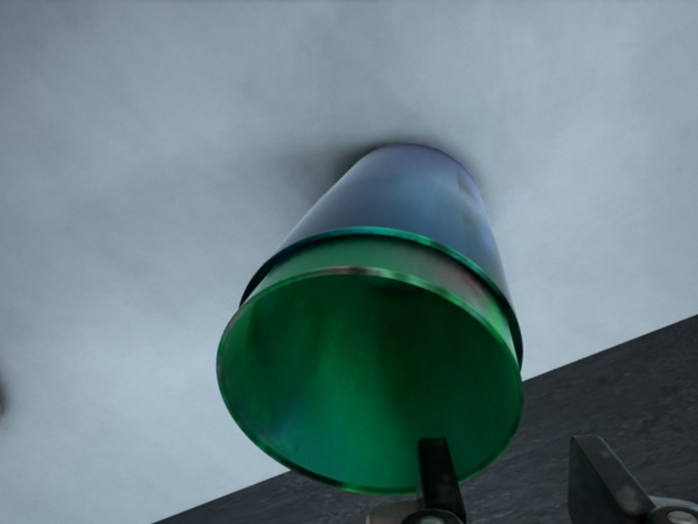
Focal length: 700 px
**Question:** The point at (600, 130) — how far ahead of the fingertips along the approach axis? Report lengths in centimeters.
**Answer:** 7.8 cm.

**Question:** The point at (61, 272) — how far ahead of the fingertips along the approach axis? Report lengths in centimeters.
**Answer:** 14.0 cm.

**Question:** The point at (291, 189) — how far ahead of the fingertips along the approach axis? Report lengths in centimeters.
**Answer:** 10.5 cm.

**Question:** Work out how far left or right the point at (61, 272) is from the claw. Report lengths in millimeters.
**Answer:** 166 mm to the left.

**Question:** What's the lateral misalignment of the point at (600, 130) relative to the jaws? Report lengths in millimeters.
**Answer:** 42 mm to the right.

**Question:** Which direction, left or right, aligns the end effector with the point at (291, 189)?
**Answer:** Left.

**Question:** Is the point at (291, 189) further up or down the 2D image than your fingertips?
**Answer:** Up.

